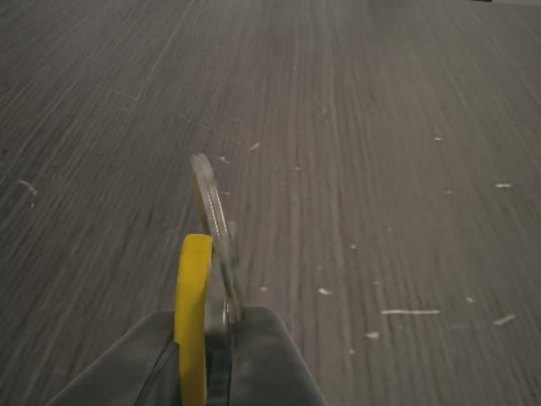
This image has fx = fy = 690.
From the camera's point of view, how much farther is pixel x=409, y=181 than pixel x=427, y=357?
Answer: ~0.084 m
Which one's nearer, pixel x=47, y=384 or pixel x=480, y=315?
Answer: pixel x=47, y=384
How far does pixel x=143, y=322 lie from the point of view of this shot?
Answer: ~0.072 m
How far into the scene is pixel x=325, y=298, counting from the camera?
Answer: ~0.198 m
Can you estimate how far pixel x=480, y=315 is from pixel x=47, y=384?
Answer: ~0.118 m
